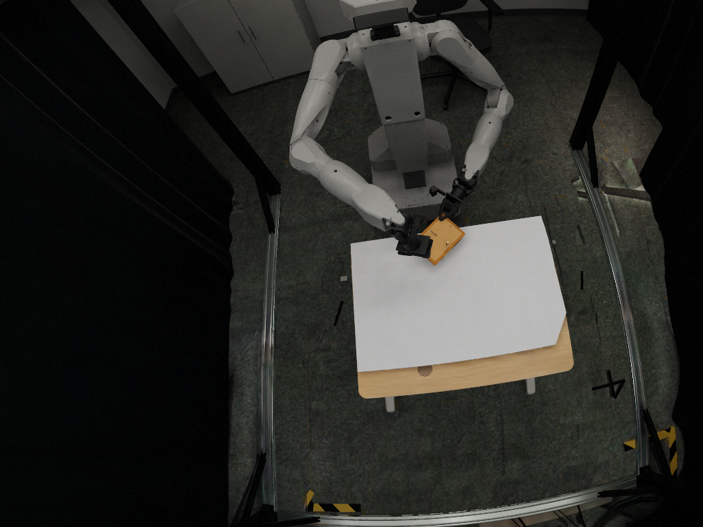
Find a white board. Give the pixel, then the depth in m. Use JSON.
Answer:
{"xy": [461, 305], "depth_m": 1.273}

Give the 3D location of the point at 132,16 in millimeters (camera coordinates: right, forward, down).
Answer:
(-908, 1077, -1027)

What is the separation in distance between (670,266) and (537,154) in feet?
3.82

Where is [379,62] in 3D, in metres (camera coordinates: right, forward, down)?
(0.098, 1.129, -0.694)

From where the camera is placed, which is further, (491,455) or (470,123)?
(470,123)

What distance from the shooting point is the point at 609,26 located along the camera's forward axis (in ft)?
3.97

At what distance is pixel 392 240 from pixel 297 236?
1.11m

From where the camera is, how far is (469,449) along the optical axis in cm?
170.3

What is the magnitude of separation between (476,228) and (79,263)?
162.3 centimetres

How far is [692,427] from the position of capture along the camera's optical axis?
4.094 feet

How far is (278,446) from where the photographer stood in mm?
1948

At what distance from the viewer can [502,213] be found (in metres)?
2.11

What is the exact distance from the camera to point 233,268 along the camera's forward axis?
243.5 cm

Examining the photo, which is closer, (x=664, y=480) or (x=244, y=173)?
(x=664, y=480)

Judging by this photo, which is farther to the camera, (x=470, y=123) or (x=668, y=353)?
(x=470, y=123)

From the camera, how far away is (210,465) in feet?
5.86

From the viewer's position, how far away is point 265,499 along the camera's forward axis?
1.81 meters

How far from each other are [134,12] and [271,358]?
1.96 metres
